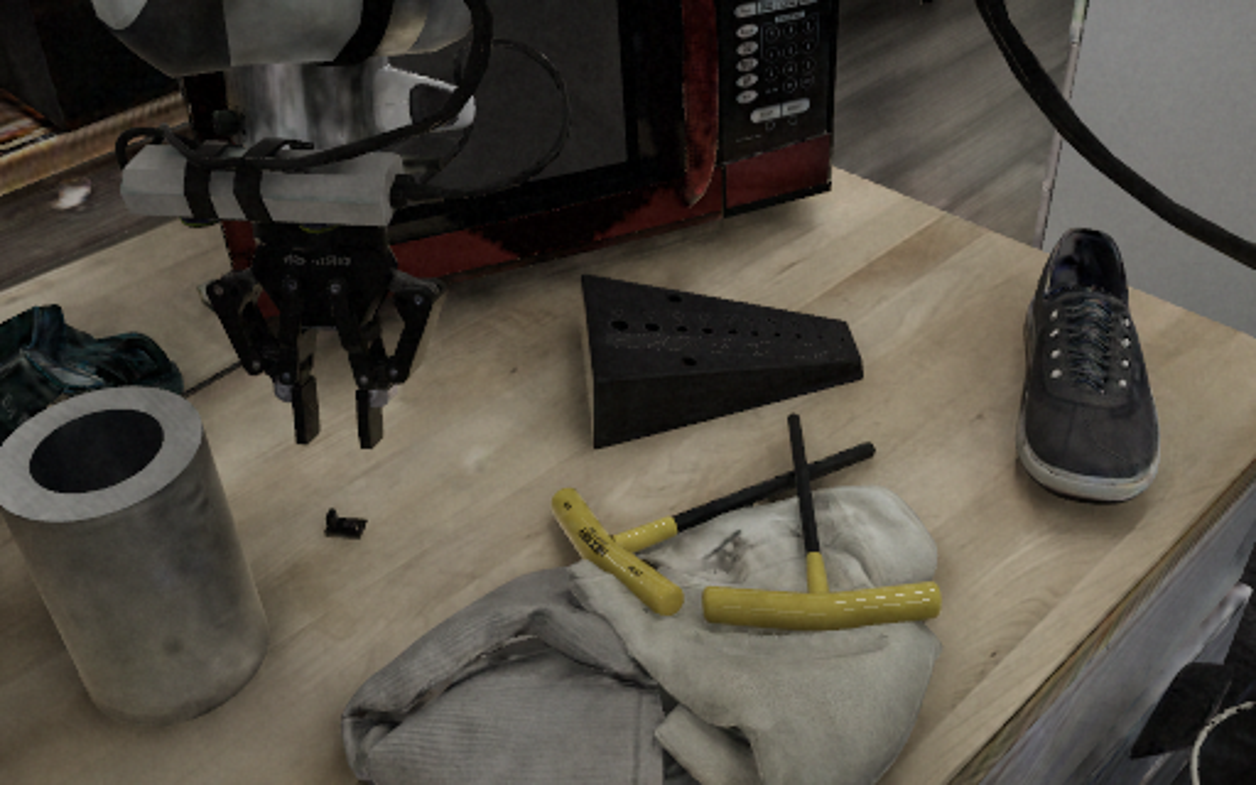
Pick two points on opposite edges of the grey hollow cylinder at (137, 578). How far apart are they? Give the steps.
Physical size ≈ 18.1 cm
Edges: (77, 395), (185, 720)
Size in the image = √((185 − 77)² + (720 − 395)²) = 342 px
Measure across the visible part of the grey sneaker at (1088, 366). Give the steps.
Physical size ≈ 8.2 cm
Edges: (1025, 366), (1145, 366)
Size in the image = 1145 − 1025 = 120 px
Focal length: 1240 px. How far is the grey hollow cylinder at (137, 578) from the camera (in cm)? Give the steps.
Depth = focal length × physical size / size in the image = 1240 × 18.1 / 342 = 65.6 cm
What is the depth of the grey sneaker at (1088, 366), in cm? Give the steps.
Depth = focal length × physical size / size in the image = 1240 × 8.2 / 120 = 84.7 cm
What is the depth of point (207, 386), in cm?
89.9
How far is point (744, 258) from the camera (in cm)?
100.4
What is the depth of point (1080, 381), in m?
0.777
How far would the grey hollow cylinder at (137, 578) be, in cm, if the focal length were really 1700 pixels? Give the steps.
Depth = focal length × physical size / size in the image = 1700 × 18.1 / 342 = 90.0 cm
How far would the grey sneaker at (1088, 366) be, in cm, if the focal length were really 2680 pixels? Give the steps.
Depth = focal length × physical size / size in the image = 2680 × 8.2 / 120 = 183.1 cm
